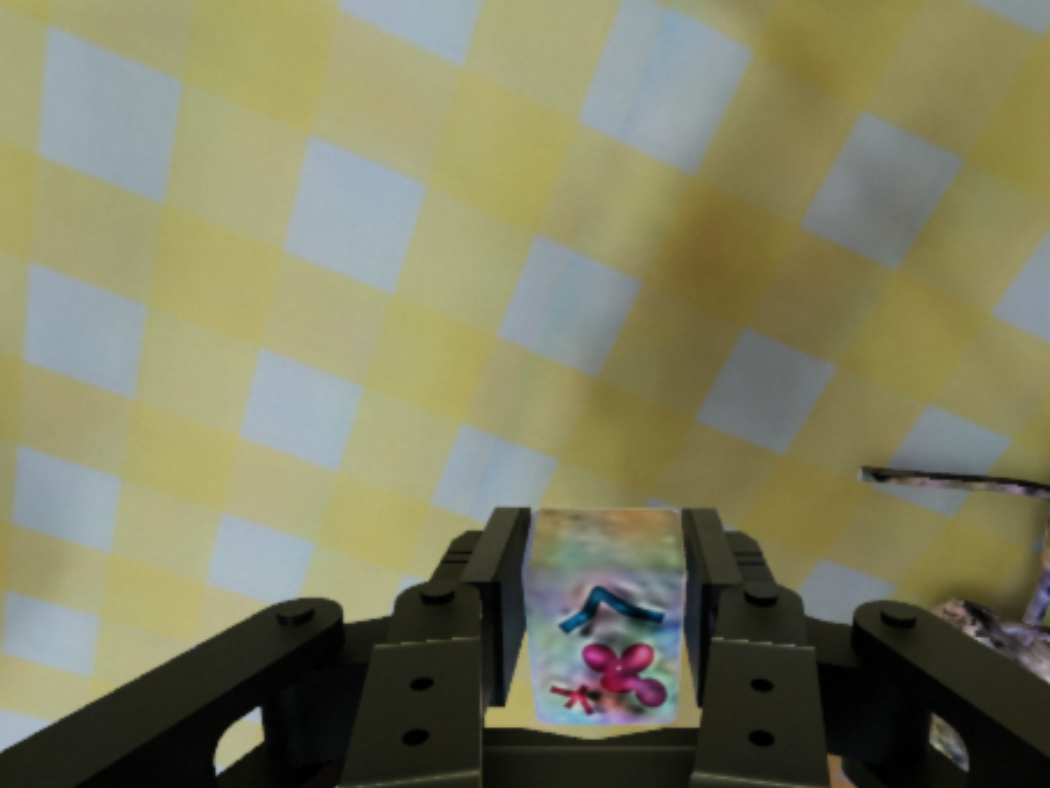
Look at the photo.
<question>Grasp planning: width of the small block? Answer in cm. Roughly is fine. Say it as you would aloud.</question>
<answer>three centimetres</answer>
<question>Measure the small block for me, longest side. Answer in cm. Roughly is fine. Say it as you would aloud.</question>
<answer>five centimetres</answer>
<question>Say the depth of the small block. Answer in cm. Roughly is fine. Say it as you would aloud.</question>
<answer>fifteen centimetres</answer>
